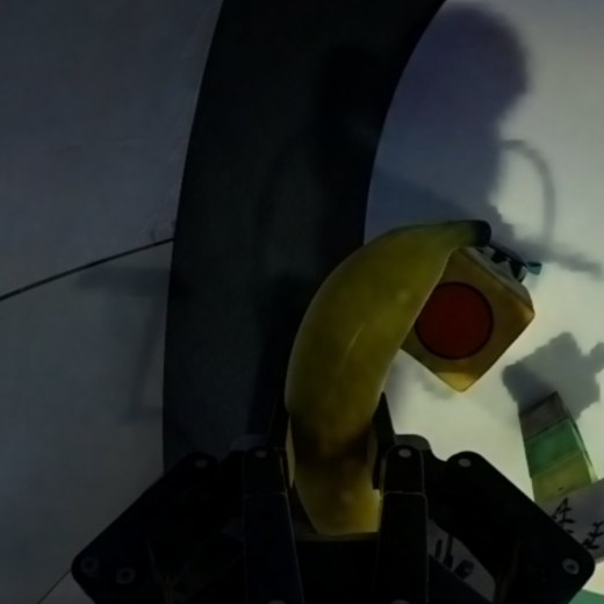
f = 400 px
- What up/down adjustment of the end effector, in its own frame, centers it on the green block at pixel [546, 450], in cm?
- 13.8 cm down
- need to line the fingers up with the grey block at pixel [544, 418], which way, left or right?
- Right
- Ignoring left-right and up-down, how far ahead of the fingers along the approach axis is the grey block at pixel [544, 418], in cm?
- 16.5 cm
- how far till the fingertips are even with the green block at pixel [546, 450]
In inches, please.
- 4.8 in
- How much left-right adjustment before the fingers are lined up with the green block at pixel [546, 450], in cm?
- 21.2 cm right
